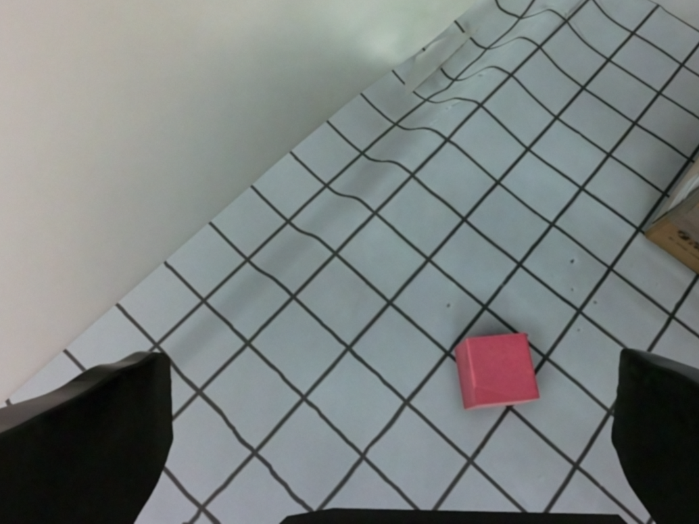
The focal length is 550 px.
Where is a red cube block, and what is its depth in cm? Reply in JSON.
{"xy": [496, 378], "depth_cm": 30.2}
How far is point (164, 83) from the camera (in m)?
0.44
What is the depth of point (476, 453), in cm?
31.9
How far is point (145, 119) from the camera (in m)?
0.43
